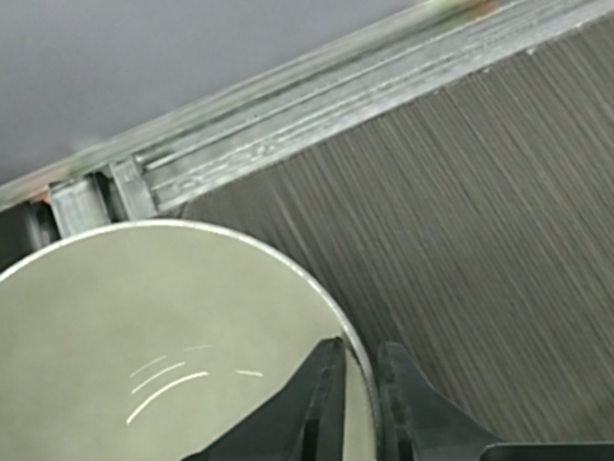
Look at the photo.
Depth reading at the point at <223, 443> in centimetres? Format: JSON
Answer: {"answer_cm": 8.2}
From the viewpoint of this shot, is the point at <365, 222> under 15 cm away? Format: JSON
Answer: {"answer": false}
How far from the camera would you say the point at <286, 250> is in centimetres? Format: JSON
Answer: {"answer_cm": 21.7}
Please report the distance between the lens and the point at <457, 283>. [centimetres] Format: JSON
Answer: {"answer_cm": 19.9}
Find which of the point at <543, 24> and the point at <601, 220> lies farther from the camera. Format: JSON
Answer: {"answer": "point at <543, 24>"}
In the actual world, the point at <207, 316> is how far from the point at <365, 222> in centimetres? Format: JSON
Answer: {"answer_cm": 7.1}
